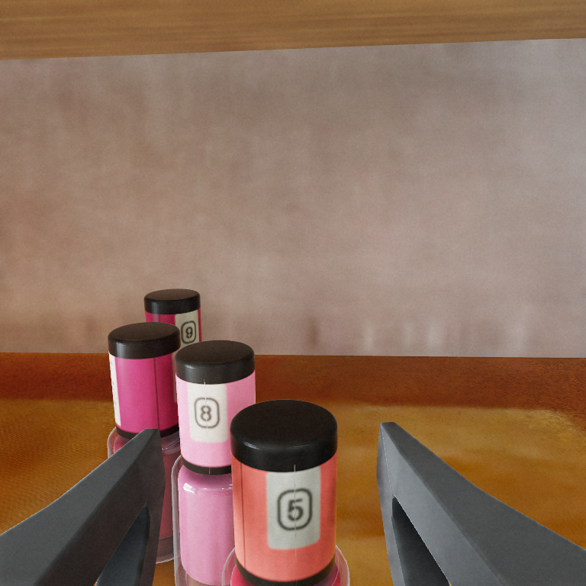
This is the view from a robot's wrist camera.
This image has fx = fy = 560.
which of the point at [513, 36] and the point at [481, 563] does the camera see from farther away The point at [513, 36].
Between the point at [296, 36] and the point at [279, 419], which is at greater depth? The point at [296, 36].
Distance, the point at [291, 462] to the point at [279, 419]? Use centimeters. 1.2 centimeters.
